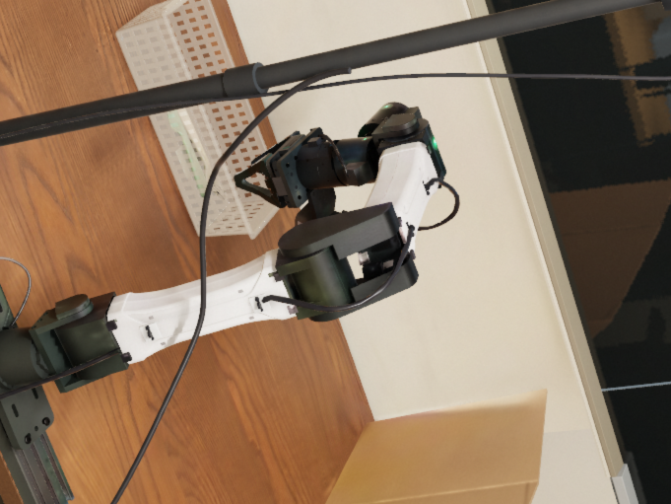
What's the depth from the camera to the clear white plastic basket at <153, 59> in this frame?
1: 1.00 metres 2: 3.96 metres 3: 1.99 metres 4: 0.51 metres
3: 1.99 metres
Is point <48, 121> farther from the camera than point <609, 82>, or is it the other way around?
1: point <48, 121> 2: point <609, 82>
2: point <609, 82>
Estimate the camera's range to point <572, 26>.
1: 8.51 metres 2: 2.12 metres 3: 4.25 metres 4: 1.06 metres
2: 2.12 metres
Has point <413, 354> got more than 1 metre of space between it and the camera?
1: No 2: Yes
2: Yes
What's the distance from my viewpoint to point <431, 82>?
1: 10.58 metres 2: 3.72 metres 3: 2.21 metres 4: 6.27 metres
3: 2.21 metres
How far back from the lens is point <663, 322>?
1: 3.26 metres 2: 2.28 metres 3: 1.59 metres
2: 2.28 metres
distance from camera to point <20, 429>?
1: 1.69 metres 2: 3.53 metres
1: 1.69 metres
